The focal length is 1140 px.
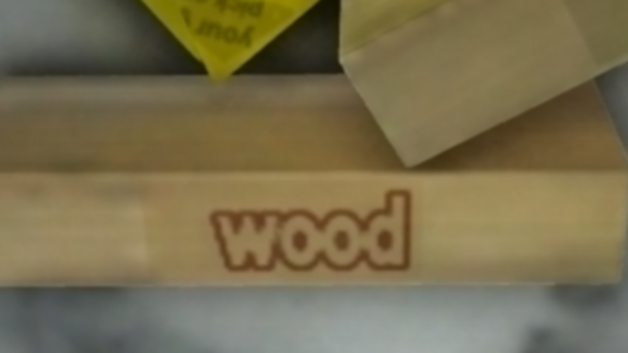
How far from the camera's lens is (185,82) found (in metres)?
0.139

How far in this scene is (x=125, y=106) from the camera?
5.27 inches

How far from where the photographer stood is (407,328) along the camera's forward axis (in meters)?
0.161

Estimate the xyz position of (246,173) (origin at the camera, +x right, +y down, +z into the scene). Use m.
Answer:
(-0.007, 0.000, 0.120)

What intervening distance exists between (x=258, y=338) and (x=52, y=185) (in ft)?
0.168

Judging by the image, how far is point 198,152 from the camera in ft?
0.406

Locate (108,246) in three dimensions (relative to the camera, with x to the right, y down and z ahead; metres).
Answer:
(-0.022, 0.008, 0.125)

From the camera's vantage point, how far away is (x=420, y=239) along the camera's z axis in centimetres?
12.3

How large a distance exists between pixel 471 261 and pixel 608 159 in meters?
0.018

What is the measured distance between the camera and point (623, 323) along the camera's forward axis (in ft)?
0.523

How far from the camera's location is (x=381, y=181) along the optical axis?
0.120m

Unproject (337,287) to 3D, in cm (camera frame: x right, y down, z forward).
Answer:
(0.3, 1.5, 15.8)

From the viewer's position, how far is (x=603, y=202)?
0.120 metres

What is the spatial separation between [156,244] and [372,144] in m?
0.026

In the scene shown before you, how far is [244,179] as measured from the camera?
0.120 meters
